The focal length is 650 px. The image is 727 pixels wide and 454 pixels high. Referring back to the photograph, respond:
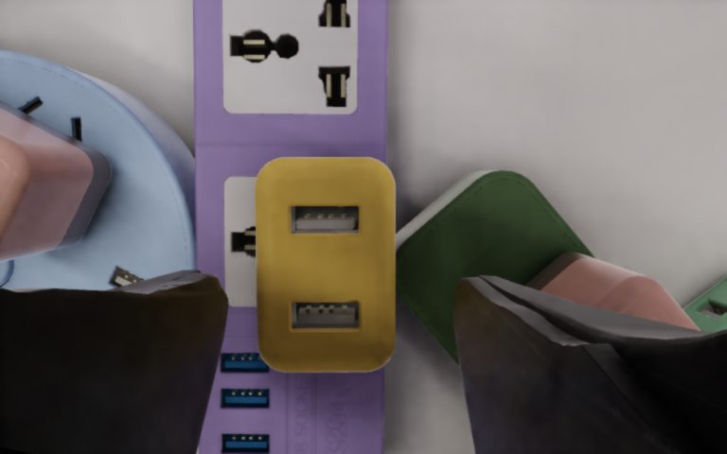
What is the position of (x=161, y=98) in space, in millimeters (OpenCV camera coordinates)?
(-61, -39, 195)

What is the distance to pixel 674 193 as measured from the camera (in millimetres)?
198

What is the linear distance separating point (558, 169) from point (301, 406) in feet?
0.338

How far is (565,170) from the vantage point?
19.7 cm

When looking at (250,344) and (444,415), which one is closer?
(250,344)

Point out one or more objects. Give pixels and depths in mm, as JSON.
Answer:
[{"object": "yellow plug", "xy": [342, 278], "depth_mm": 121}]

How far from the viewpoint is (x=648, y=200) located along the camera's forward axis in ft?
0.650

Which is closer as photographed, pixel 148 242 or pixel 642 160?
pixel 148 242

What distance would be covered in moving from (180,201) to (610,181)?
126 mm

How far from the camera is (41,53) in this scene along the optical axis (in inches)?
7.63

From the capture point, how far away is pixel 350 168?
0.392 ft

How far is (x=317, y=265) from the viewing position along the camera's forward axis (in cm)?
12.0

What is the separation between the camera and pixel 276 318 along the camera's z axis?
0.121 metres

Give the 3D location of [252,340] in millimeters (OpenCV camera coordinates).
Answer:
(-29, 30, 169)

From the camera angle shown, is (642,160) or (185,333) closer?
(185,333)

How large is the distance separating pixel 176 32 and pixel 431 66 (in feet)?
0.252

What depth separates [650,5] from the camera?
0.635 ft

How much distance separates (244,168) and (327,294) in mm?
57
